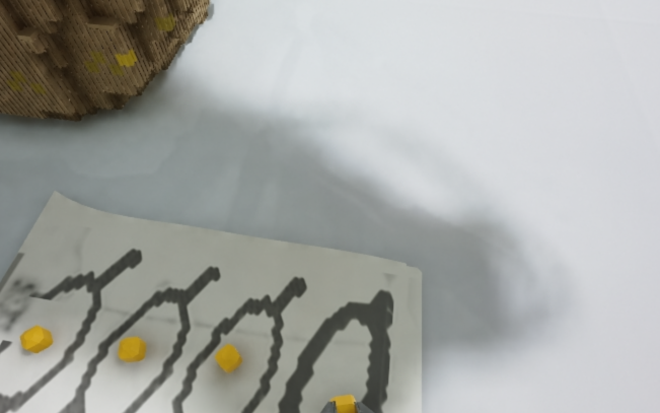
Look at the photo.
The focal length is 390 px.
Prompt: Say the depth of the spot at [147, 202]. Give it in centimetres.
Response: 18.5 centimetres

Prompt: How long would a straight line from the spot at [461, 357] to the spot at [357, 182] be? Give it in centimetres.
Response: 9.2 centimetres

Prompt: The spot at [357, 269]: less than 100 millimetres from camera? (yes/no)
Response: No

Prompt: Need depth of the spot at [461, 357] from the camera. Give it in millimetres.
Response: 149 millimetres

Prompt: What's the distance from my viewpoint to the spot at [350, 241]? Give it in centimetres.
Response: 17.6 centimetres

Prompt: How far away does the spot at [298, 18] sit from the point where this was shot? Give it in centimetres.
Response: 27.4 centimetres

